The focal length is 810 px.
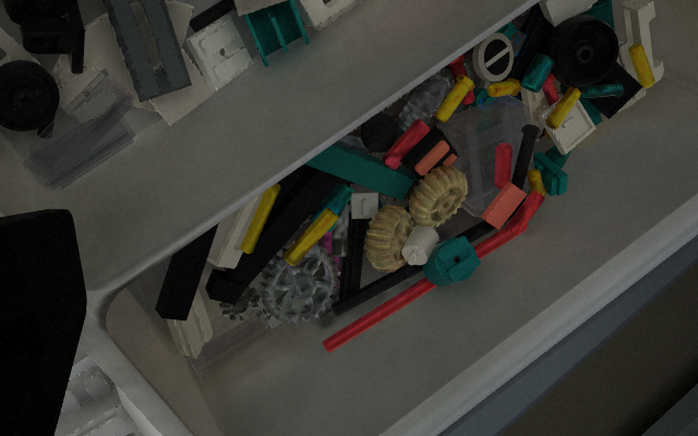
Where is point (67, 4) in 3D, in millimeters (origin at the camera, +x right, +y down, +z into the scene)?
(-76, -58, 217)

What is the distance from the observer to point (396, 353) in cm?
25.7

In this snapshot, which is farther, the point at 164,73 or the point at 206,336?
the point at 206,336

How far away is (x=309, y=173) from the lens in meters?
0.260

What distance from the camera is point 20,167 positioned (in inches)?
8.87

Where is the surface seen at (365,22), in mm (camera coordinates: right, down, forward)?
(5, -58, 238)

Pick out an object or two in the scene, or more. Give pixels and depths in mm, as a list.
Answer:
- grey cog (301,282): 263 mm
- white square plate (580,119): 282 mm
- black pulley (32,77): 216 mm
- black wheel (569,47): 270 mm
- teal tube (532,82): 267 mm
- grey slotted bar (161,28): 224 mm

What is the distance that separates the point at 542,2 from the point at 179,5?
119 millimetres

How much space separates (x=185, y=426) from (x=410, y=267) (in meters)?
0.096

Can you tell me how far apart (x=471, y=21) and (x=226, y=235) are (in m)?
0.098

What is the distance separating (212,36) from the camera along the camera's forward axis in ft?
0.778

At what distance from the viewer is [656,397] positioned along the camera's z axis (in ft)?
4.845

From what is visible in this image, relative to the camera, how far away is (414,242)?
25.9cm

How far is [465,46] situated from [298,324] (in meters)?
0.124

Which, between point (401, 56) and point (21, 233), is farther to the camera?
point (401, 56)

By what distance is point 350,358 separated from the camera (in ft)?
0.861

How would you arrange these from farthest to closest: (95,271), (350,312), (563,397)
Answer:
1. (563,397)
2. (350,312)
3. (95,271)

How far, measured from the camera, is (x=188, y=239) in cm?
18.8
